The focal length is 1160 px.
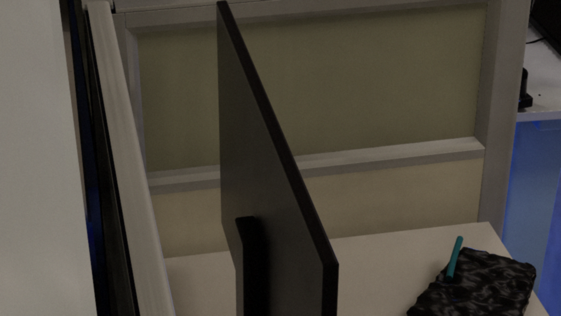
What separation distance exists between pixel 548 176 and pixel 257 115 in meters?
1.313

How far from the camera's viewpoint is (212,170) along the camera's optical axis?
5.802ft

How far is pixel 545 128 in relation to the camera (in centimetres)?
228.7

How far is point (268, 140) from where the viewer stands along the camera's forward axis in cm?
125.2

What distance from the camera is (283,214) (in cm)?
120.7

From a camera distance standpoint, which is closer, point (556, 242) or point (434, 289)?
point (434, 289)

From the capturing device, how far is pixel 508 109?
1811 millimetres

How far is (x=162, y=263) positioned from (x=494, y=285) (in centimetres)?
74.9

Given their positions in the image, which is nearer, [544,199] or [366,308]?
[366,308]

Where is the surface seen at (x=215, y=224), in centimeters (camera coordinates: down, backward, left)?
(10.4, -181.3, 10.2)

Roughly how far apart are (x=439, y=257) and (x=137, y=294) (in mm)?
885

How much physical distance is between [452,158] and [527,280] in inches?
9.44

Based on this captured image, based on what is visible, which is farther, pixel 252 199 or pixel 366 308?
pixel 366 308

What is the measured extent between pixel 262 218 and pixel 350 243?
54.4 cm

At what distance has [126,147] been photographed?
125.3cm

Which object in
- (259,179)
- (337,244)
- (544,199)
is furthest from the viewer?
(544,199)

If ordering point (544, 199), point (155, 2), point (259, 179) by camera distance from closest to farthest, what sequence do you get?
point (259, 179) → point (155, 2) → point (544, 199)

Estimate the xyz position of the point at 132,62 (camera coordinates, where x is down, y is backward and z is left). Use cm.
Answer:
(-13.5, -164.3, 20.9)

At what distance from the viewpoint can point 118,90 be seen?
1365mm

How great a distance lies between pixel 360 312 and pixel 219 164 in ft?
1.010

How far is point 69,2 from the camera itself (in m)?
2.894

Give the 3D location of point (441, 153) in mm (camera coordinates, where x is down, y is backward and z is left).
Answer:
(-7, -1829, -253)

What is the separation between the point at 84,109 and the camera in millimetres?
3034
